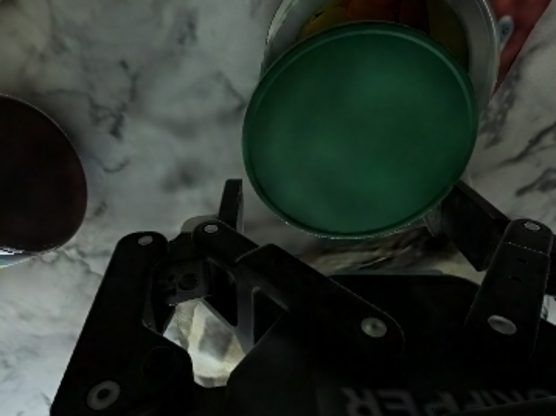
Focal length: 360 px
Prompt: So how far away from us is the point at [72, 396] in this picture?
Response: About 6.3 centimetres.

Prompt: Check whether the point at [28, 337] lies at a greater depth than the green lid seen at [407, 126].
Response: Yes.

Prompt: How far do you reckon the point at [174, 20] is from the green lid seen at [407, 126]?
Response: About 12.3 centimetres.

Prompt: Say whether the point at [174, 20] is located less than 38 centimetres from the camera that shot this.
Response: Yes.

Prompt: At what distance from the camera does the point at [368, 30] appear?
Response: About 11.4 centimetres.

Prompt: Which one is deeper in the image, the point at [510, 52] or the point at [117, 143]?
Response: The point at [117, 143].

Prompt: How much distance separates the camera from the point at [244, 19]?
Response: About 17.2 centimetres.

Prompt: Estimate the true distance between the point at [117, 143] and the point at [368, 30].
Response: About 15.6 centimetres.

